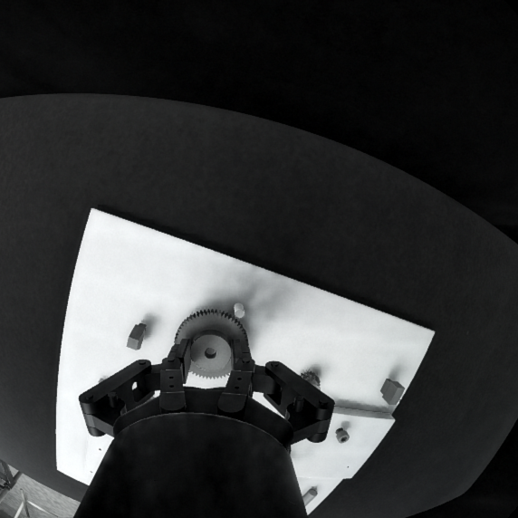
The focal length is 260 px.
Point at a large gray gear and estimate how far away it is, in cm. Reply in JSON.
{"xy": [201, 330], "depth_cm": 21.0}
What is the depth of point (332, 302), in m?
0.223
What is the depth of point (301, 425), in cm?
10.7
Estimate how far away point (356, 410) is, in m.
0.233
